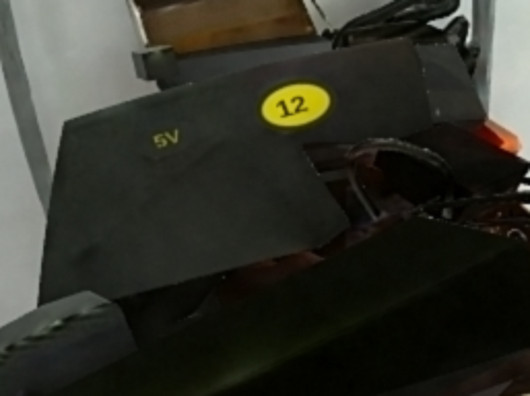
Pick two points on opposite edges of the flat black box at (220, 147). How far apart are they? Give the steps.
True span ~ 11.1 cm
Opposite edges: (203, 80), (250, 263)
Apparent span = sqrt((250 - 203)**2 + (263 - 80)**2) = 189 px
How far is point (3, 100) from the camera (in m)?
0.513
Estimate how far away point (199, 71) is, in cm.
44.6
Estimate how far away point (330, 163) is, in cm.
42.7
